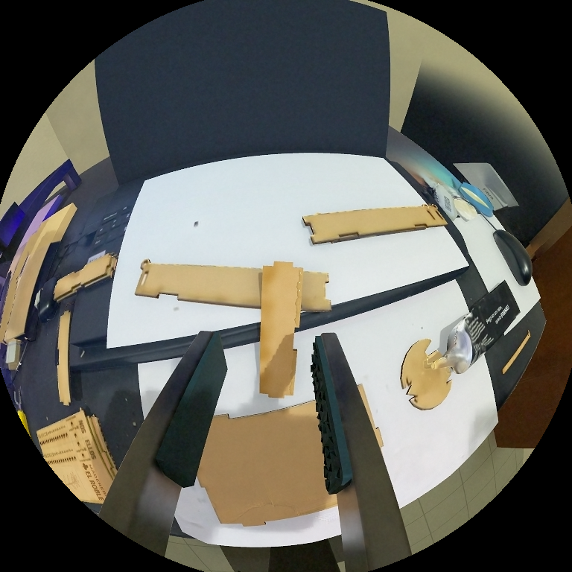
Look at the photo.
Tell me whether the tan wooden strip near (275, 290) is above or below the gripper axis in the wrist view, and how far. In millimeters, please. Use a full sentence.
The up/down move of the end effector in its own frame that lines it up with the tan wooden strip near (275, 290) is 12 mm up.

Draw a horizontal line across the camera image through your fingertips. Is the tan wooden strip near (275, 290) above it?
Yes.

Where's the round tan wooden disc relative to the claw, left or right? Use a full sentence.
Relative to the gripper, the round tan wooden disc is on the right.

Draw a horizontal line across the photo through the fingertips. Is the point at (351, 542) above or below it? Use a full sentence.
The point at (351, 542) appears below the fingertips in the photo.

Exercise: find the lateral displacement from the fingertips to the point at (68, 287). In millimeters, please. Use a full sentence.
Measured sideways from the fingers, the position of the point at (68, 287) is 188 mm to the left.

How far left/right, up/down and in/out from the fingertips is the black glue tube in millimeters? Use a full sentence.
Getting the fingertips onto the black glue tube requires moving 158 mm to the right, 29 mm down and 26 mm forward.

